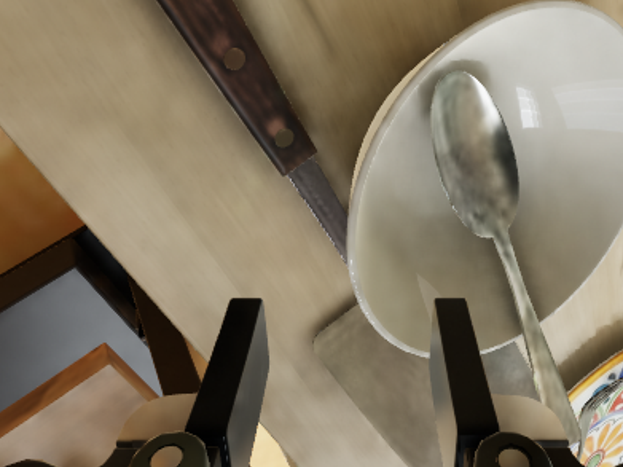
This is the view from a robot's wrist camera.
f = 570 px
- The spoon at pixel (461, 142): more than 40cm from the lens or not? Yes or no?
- No
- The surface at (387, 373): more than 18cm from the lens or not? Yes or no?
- Yes
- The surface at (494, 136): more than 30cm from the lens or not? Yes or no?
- No
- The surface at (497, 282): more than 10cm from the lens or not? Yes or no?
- Yes
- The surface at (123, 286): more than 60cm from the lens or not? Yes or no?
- Yes
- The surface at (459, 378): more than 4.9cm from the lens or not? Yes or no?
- Yes
